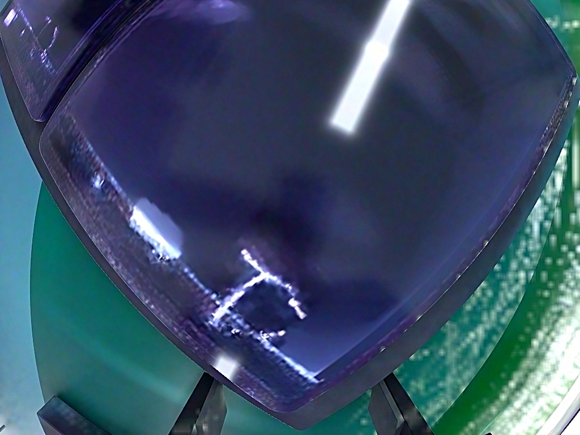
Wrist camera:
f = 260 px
Please say distance from gripper finger tip until point (x=83, y=421). Tell me briefly.
Answer: Point (x=83, y=421) is located 21.9 centimetres from the end effector's fingertips.
